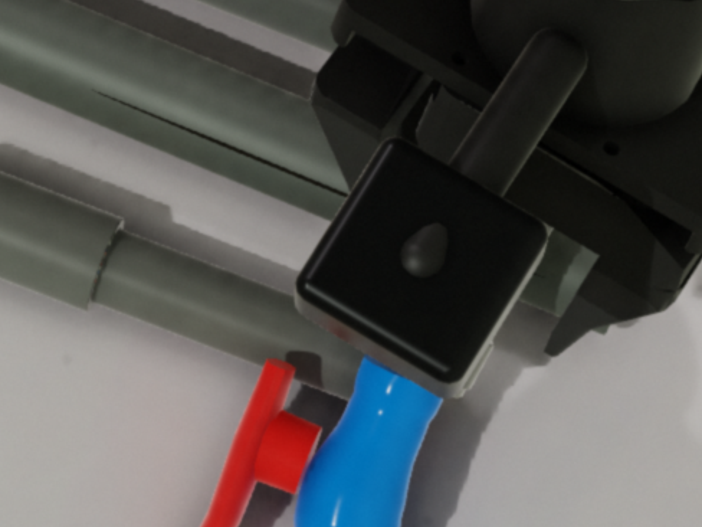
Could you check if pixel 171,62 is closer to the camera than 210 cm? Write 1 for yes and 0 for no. 1
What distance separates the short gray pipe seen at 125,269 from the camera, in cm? I'd estimate 103.0 cm.
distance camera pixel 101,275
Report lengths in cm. I'd say 103.1 cm.
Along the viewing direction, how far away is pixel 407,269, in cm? 84.6 cm.
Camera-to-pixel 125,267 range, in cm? About 103.0 cm.
